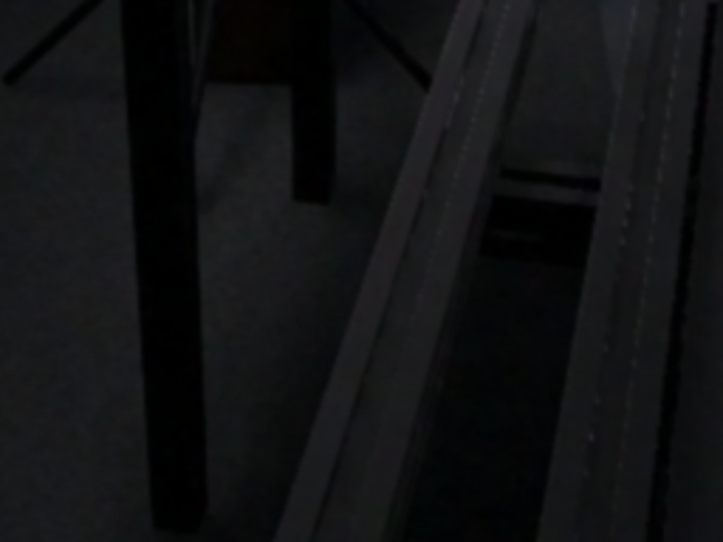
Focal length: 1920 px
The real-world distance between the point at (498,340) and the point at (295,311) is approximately 0.2 metres.
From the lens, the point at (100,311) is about 1.9 metres away.
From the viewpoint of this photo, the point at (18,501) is 1.7 metres away.
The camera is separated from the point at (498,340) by 1.9 metres.
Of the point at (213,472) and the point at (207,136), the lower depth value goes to the point at (213,472).
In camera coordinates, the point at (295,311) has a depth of 1.9 metres.
